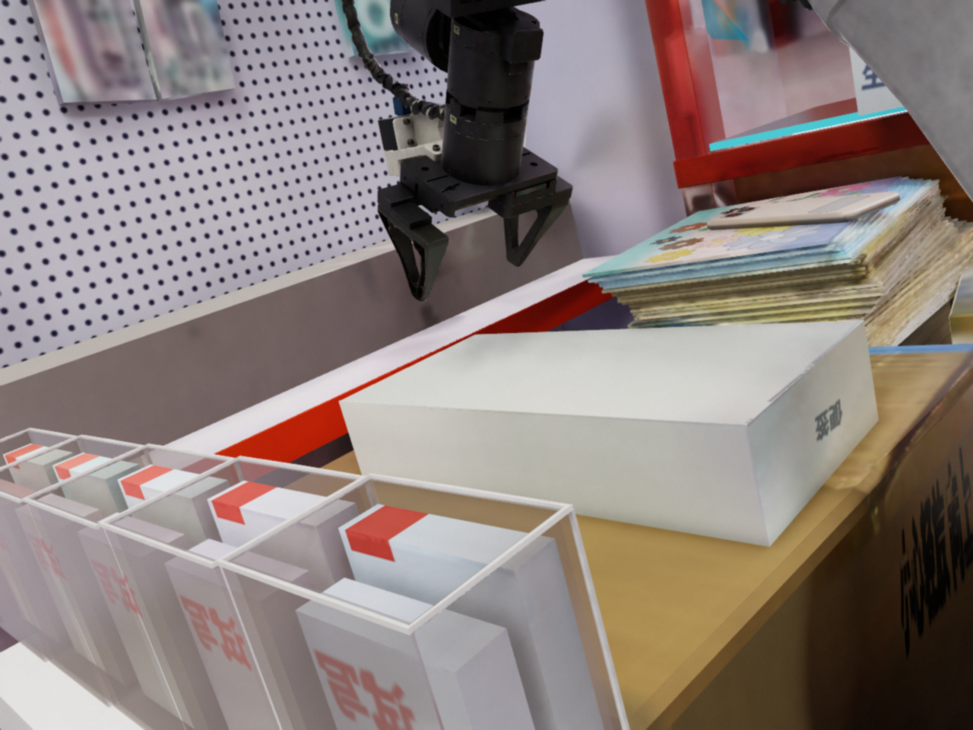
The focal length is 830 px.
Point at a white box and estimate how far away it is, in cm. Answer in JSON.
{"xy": [747, 388], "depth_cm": 42.0}
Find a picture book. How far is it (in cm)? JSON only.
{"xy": [694, 236], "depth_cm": 79.0}
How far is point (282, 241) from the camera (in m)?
0.97
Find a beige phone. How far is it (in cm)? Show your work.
Location: (856, 204)
Opposite edges: (707, 222), (894, 204)
Apparent size = sqrt((894 - 707)^2 + (222 - 204)^2) = 188 px
True size: about 16.6 cm
Distance from the camera = focal length * true size / apparent size = 830 * 16.6 / 188 = 73.3 cm
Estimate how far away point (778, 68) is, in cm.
113.5
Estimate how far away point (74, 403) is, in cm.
67.6
